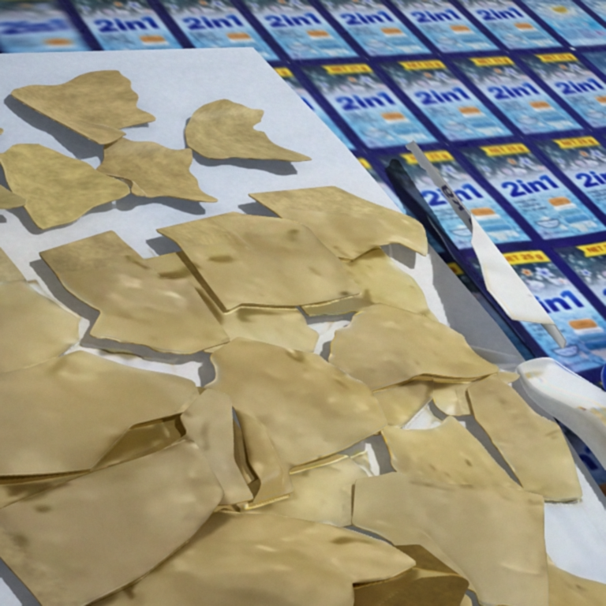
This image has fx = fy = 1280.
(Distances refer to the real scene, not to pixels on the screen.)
The segment joining the spot at (173, 277) and the spot at (31, 207) has a length of 10.1 cm.
The thin tan chip at pixel (224, 127) appears at a camera distance of 91.5 cm.
The distance between the lens and the spot at (52, 8) is 98.7 cm.
The distance between the camera and the spot at (21, 553) comes out to 58.0 cm.
From where the picture was taken, the spot at (399, 253) is about 85.2 cm away.
As far as I can tell, the spot at (421, 54) is 109.3 cm from the camera.
